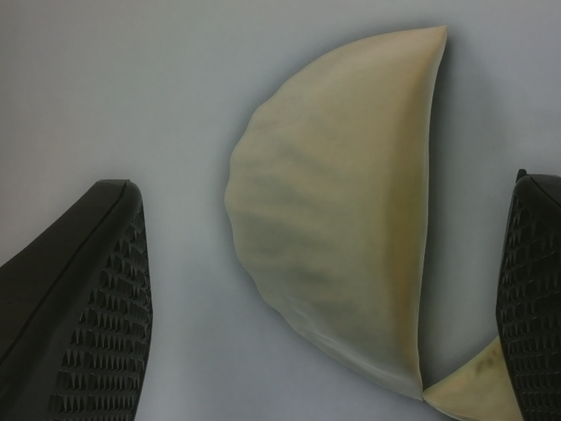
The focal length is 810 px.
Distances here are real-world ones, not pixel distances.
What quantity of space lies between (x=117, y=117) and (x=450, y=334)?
0.07 m

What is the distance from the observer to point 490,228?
133 millimetres

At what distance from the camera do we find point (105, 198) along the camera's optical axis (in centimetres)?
9.9

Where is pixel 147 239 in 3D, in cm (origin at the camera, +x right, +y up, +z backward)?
(-2.2, -0.5, -13.5)

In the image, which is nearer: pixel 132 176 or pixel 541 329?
pixel 541 329

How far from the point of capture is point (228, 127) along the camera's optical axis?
13.2 centimetres

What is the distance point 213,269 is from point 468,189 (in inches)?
1.73

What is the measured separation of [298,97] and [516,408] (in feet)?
0.19

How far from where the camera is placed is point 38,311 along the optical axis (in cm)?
7.4

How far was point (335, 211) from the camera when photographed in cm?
11.0

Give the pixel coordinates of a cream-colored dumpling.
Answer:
(363, 157)

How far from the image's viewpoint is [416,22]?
0.13 metres

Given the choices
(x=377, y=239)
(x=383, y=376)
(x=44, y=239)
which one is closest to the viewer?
(x=44, y=239)

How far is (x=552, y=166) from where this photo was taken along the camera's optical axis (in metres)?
0.13

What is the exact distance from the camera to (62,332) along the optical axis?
0.07m

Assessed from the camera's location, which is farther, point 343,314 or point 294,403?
point 294,403

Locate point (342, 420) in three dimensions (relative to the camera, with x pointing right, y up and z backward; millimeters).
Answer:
(11, -36, -138)
